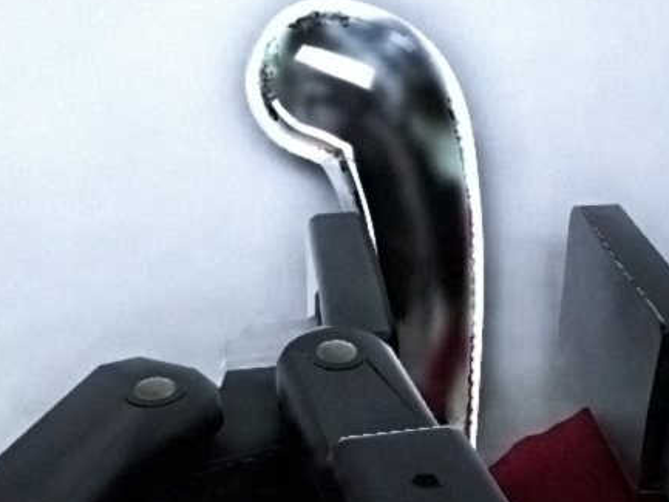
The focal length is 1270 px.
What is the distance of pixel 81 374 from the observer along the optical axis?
192 mm

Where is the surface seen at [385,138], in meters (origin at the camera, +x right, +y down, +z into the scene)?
(0.007, -0.015, 0.171)

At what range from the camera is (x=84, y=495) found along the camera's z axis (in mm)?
103

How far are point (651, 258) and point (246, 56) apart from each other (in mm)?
65

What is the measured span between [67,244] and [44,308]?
1.1cm

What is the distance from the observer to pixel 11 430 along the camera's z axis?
193 millimetres

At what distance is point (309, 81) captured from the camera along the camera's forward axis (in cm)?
16.8

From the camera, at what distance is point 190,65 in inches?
7.20

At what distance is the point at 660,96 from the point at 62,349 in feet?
0.312

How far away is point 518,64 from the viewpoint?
18.6cm

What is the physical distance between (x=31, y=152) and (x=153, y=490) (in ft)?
0.266

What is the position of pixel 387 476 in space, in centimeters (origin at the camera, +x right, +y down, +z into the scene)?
(0.4, 1.8, 9.9)

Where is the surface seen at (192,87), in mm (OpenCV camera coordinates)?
(-21, -24, 184)

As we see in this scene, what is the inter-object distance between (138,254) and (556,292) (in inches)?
2.48

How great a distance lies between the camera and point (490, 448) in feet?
0.653

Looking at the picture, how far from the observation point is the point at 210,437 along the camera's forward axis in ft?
0.390

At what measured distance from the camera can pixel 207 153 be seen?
0.610 feet
